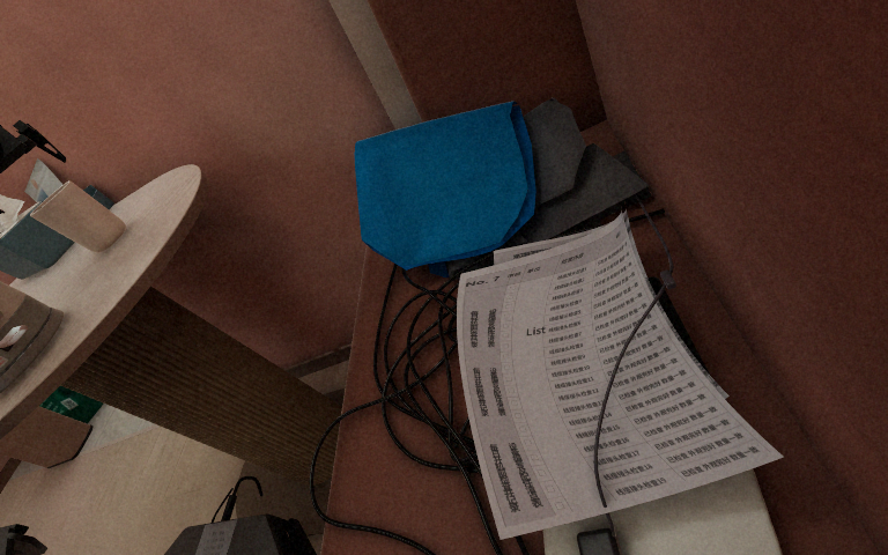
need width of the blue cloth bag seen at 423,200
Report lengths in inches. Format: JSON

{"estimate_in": 11.9}

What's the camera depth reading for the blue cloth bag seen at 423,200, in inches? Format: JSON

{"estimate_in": 27.9}

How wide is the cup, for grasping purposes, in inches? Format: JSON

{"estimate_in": 2.7}

